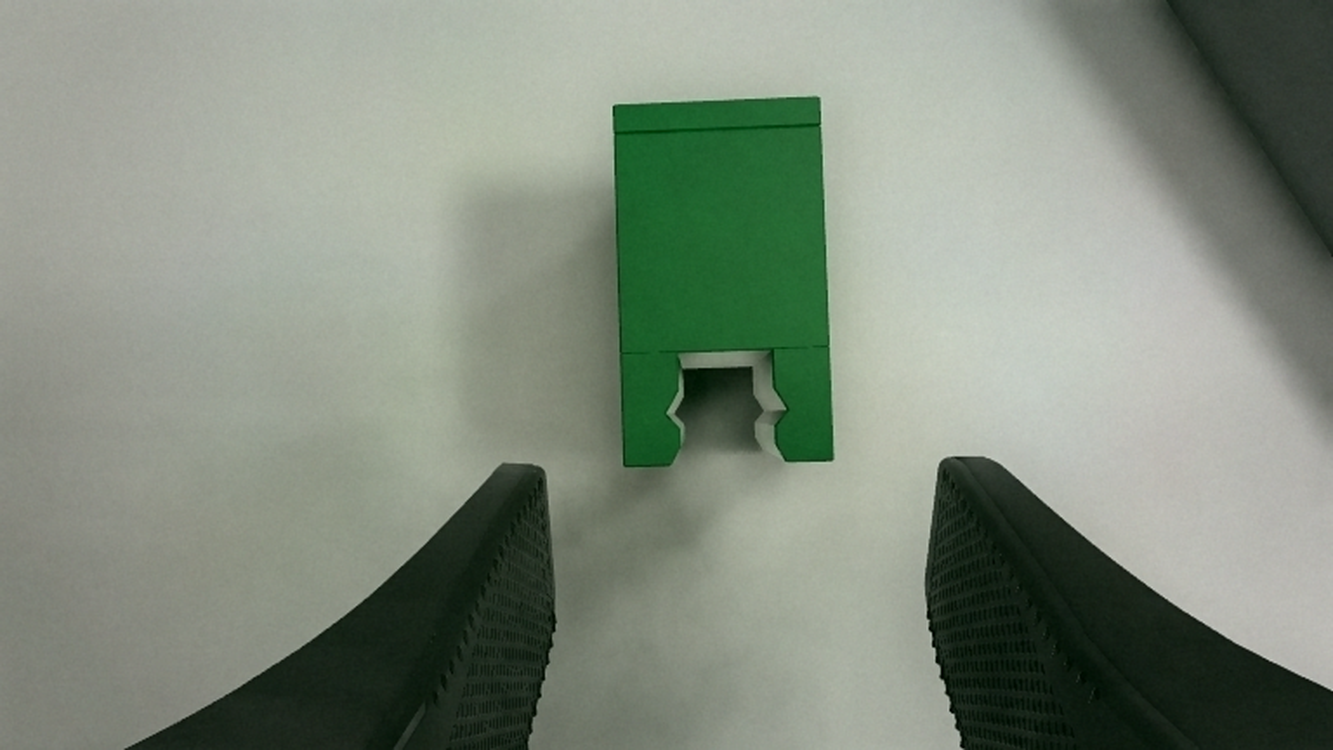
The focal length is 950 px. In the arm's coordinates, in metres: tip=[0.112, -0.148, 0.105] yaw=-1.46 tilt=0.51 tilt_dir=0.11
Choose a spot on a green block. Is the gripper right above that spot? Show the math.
Green block: pixel (747, 292)
Going straight down, the gripper lands at: (725, 485)
Offset right in the image ≈ 0.002 m
Offset up in the image ≈ 0.029 m
Image right, in the arm's axes = (cos(yaw), sin(yaw)) = (cos(-1.46), sin(-1.46)) = (0.111, -0.994)
Image up, in the arm's axes = (-sin(yaw), cos(yaw)) = (0.994, 0.111)
Move = offset right × image right + offset up × image up = 0.002 × (0.111, -0.994) + 0.029 × (0.994, 0.111) = (0.029, 0.001) m
New position = tip + move = (0.112, -0.148) + (0.029, 0.001) = (0.141, -0.147) m
Distance to move = √(0.029² + 0.001²) = 0.029 m
Lined up (within 0.02 m)? 0.029 ≥ 0.02, so no
